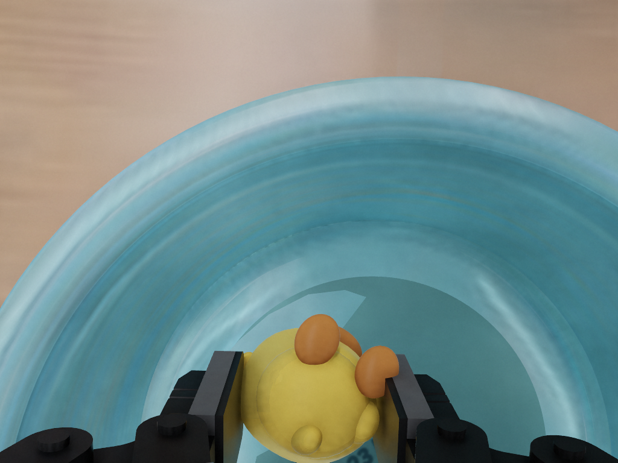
What distance is the small yellow toy at x=307, y=386 from the camera at? Answer: 13.3 cm
I wonder if the point at x=331, y=342 is further away from the camera than the point at x=364, y=304. True or false? Answer: false
Determine the distance from the point at x=331, y=342 to the small yellow toy at x=307, y=386. Answer: 1.0 cm
